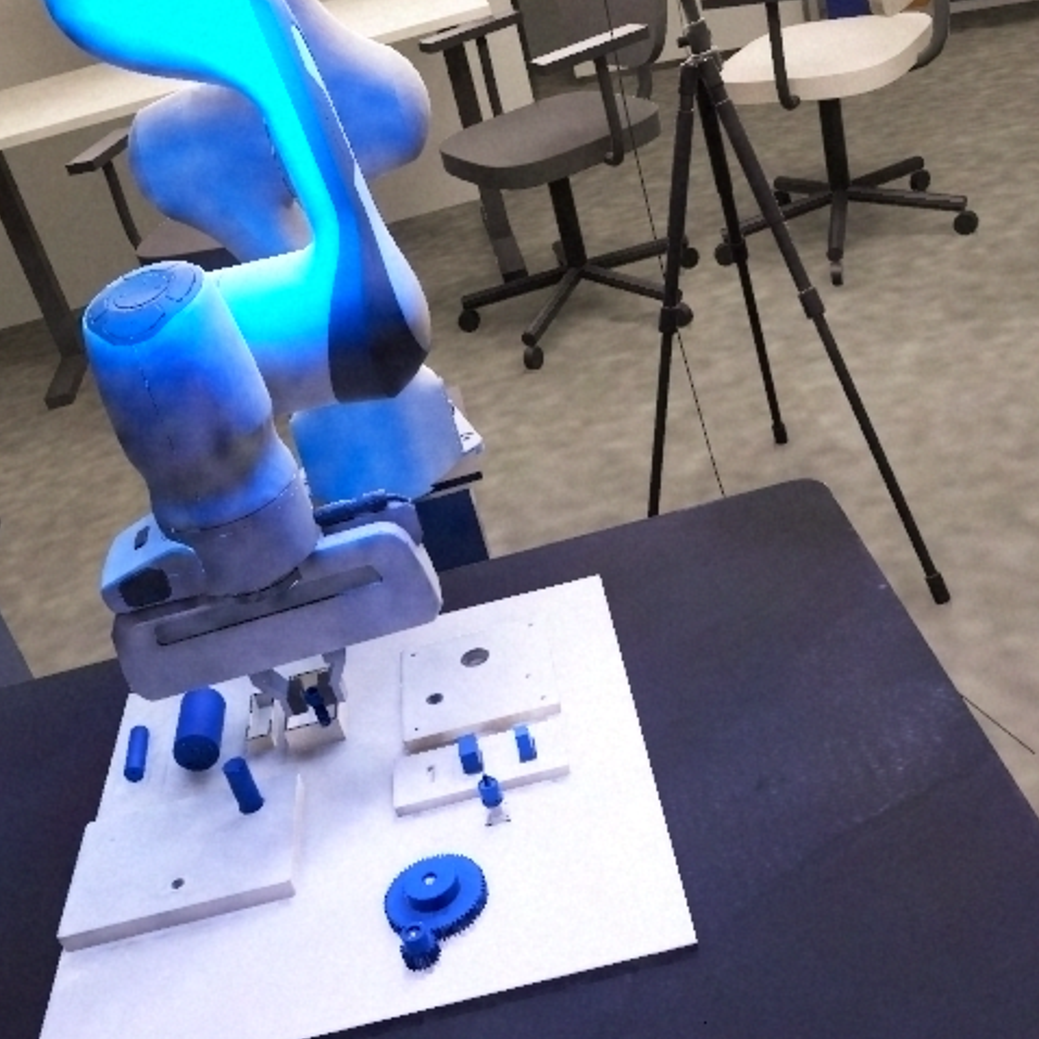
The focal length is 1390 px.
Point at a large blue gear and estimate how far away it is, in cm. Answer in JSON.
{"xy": [455, 890], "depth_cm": 81.4}
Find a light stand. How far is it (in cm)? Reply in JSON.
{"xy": [711, 90], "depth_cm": 204.4}
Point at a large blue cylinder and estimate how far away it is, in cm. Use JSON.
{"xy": [207, 733], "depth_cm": 98.5}
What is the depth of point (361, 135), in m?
1.13
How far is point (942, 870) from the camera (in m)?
0.77
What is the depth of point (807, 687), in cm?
92.7
